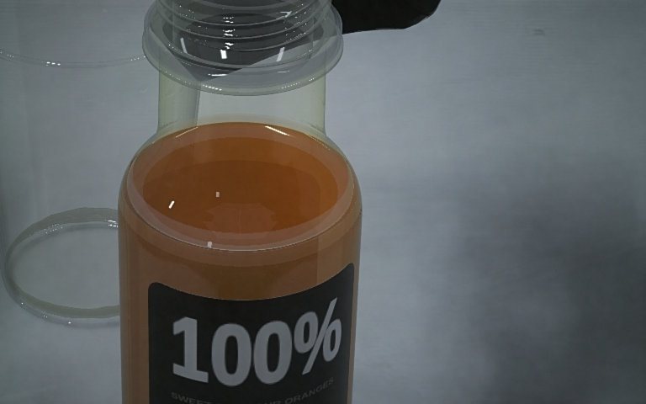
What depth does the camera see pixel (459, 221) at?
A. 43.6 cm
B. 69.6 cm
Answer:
B
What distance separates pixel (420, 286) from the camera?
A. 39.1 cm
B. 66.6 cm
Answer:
B
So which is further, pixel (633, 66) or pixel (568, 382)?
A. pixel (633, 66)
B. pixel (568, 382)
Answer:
A
